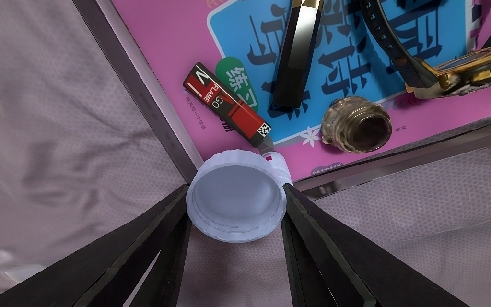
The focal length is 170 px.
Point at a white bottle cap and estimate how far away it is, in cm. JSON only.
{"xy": [249, 199], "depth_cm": 10.5}
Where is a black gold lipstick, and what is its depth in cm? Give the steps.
Pixel: (291, 56)
Edges: (281, 49), (313, 55)
Span in the image = sqrt((313 - 281)^2 + (55 - 49)^2) = 33 px
Real span ≈ 2.3 cm
Distance from the camera = focal length * real span / span in the image = 170 * 2.3 / 33 = 11.8 cm
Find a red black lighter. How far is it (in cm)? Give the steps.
Pixel: (222, 104)
Edges: (189, 72), (264, 137)
Span in the image = sqrt((264 - 189)^2 + (137 - 72)^2) = 99 px
Real span ≈ 8.0 cm
Distance from the camera = focal length * real span / span in the image = 170 * 8.0 / 99 = 13.7 cm
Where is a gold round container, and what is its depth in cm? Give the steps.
Pixel: (367, 134)
Edges: (347, 152), (367, 99)
Span in the image = sqrt((367 - 347)^2 + (152 - 99)^2) = 57 px
Real span ≈ 4.8 cm
Distance from the camera = focal length * real span / span in the image = 170 * 4.8 / 57 = 14.3 cm
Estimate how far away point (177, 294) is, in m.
0.076
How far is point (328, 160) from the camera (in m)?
0.169
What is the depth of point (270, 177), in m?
0.080
